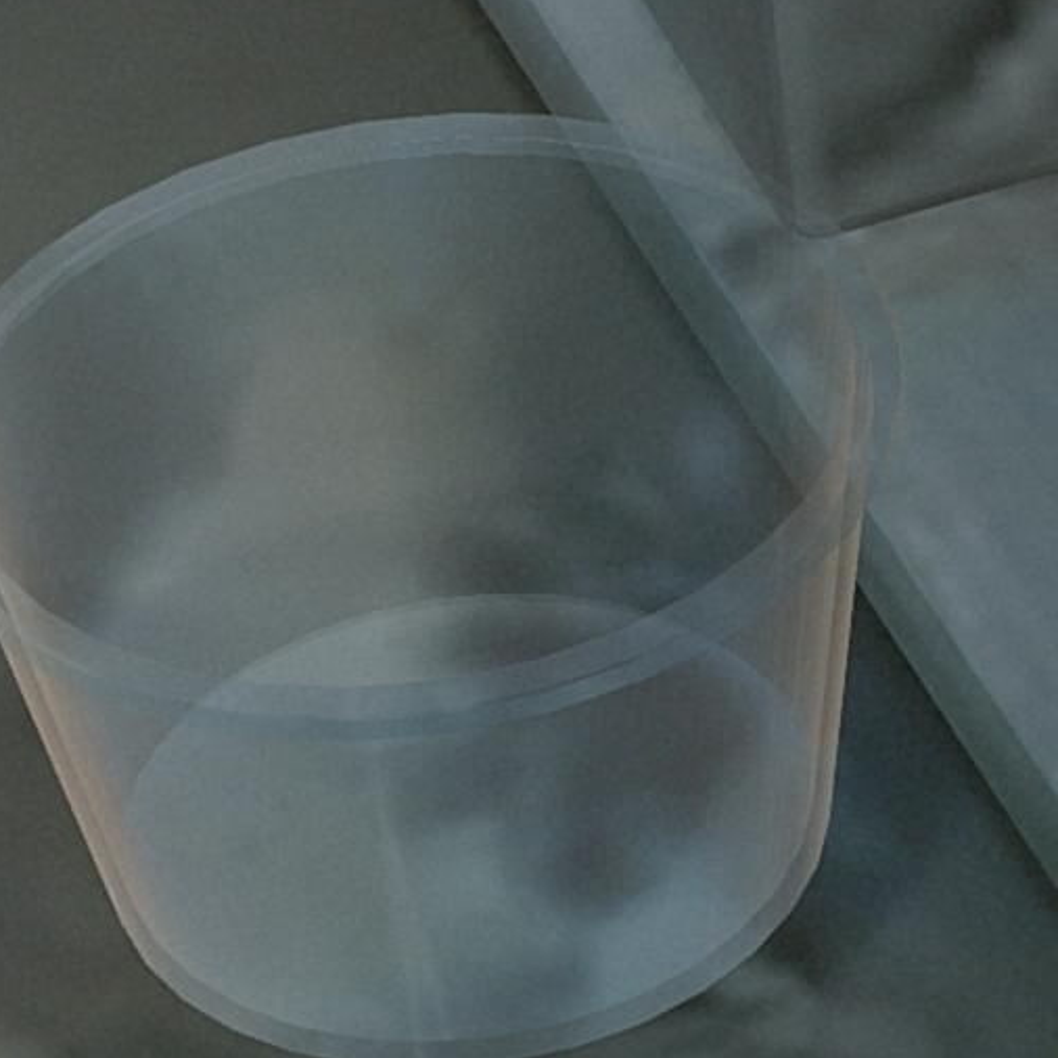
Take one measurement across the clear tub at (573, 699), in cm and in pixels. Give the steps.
True size ~ 13.6 cm
Edges: (294, 1051), (465, 112)
Size in the image = sqrt((465 - 294)**2 + (1051 - 112)**2) = 954 px
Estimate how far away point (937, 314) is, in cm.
111.4
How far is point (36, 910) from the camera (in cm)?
109.1
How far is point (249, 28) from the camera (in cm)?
125.5
